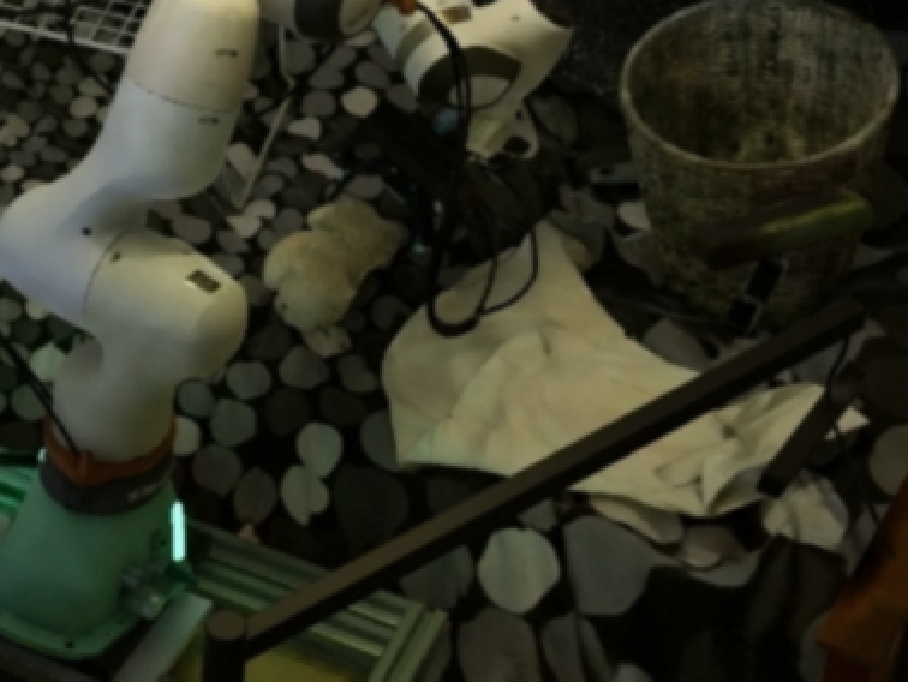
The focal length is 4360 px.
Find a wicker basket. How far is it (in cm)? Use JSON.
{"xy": [702, 190], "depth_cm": 435.3}
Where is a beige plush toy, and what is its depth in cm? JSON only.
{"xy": [335, 253], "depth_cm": 444.8}
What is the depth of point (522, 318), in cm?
446.1
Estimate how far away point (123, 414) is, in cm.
397.7
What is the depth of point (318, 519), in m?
4.318
